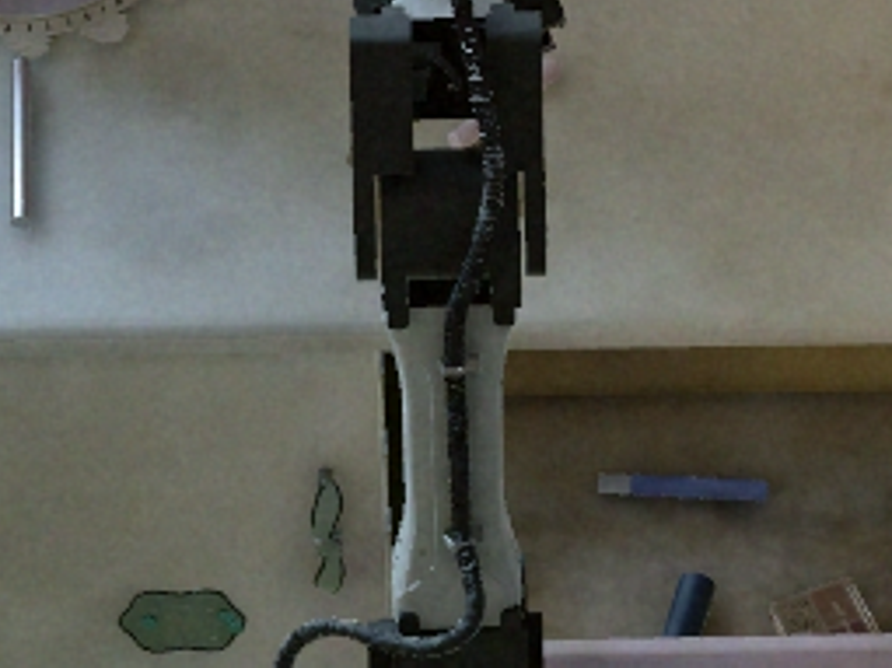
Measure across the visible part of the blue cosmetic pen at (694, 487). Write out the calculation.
True size: about 9.8 cm
Edge pixels: (598, 483), (765, 491)
Apparent size = sqrt((765 - 598)^2 + (491 - 483)^2) = 167 px
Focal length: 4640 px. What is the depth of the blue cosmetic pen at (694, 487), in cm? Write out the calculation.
Depth = focal length * true size / apparent size = 4640 * 9.8 / 167 = 272.3 cm
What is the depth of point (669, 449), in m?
2.75
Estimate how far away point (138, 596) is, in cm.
281.1
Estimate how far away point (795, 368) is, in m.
2.77
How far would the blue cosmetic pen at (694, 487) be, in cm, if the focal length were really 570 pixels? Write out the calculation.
Depth = focal length * true size / apparent size = 570 * 9.8 / 167 = 33.4 cm
